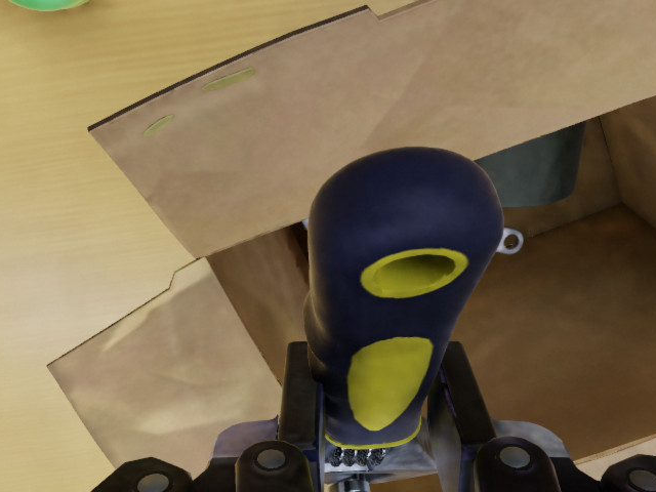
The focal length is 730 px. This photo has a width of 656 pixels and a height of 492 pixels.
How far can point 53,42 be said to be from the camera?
0.48 m

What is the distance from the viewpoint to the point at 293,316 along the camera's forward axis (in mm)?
403

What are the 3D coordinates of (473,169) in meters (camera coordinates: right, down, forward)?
(0.019, -0.010, 0.097)

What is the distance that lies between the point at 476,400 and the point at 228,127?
13.2cm

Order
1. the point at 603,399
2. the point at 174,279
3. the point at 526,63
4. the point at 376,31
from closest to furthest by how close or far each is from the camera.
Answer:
the point at 376,31 → the point at 526,63 → the point at 174,279 → the point at 603,399

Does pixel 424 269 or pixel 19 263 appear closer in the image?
pixel 424 269

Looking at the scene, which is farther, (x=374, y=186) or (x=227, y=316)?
(x=227, y=316)

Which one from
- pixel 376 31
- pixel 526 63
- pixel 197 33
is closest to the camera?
pixel 376 31

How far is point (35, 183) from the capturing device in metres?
0.52

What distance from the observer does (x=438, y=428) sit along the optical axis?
0.477ft

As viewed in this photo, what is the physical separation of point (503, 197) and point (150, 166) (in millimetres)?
228

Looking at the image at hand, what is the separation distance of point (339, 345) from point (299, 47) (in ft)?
0.40

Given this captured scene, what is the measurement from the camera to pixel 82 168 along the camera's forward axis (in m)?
0.52

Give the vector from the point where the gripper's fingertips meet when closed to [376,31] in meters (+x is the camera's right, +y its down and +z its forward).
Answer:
(0.004, -0.094, 0.056)

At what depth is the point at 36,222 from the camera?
1.737ft

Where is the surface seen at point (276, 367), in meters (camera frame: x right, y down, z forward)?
(-0.023, 0.054, 0.325)

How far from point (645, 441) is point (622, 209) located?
232 millimetres

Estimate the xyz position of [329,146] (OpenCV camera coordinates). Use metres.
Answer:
(0.001, -0.035, 0.256)

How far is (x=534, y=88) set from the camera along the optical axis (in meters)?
0.26

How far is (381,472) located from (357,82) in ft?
0.40

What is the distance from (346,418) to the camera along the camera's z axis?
6.08 inches

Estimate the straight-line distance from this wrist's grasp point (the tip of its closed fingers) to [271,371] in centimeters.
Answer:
15.7

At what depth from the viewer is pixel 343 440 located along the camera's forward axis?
0.17m

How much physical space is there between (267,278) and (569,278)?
0.711ft

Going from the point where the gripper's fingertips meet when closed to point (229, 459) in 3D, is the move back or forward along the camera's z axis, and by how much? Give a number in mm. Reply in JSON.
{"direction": "back", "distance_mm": 38}

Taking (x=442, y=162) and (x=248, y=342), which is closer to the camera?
(x=442, y=162)

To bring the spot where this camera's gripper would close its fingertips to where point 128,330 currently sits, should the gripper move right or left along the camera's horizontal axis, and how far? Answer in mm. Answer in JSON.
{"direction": "left", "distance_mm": 90}
